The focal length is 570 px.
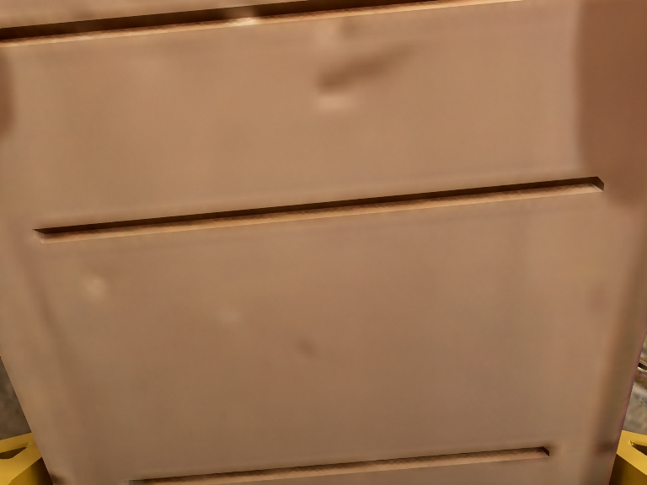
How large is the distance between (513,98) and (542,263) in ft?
0.058

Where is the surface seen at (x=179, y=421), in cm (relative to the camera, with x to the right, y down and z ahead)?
(-1.7, 2.1, 6.6)

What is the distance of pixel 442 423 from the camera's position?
6.7 centimetres

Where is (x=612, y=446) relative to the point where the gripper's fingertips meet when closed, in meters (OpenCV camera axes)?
(0.034, -0.008, -0.020)

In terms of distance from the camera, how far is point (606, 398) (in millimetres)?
66

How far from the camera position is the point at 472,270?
60 mm

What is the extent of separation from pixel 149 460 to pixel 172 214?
3.1 centimetres

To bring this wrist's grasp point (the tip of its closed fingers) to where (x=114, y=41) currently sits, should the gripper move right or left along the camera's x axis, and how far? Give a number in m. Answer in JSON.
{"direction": "left", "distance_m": 0.020}

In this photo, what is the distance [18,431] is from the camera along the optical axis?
0.977ft

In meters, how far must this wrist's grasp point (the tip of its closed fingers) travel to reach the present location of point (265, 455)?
0.023

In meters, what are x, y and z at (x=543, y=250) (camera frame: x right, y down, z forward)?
(0.023, 0.001, 0.059)

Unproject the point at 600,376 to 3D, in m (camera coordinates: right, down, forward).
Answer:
(0.032, 0.015, 0.065)

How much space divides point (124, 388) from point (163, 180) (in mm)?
25

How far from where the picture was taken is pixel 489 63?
0.053 meters

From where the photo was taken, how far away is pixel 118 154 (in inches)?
2.17

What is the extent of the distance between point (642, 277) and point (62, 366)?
64mm

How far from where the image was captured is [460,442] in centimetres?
6.8

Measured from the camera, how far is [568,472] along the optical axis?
0.069 metres

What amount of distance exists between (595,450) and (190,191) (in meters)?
0.056

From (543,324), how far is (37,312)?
55 millimetres

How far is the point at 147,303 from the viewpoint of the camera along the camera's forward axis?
6.1cm
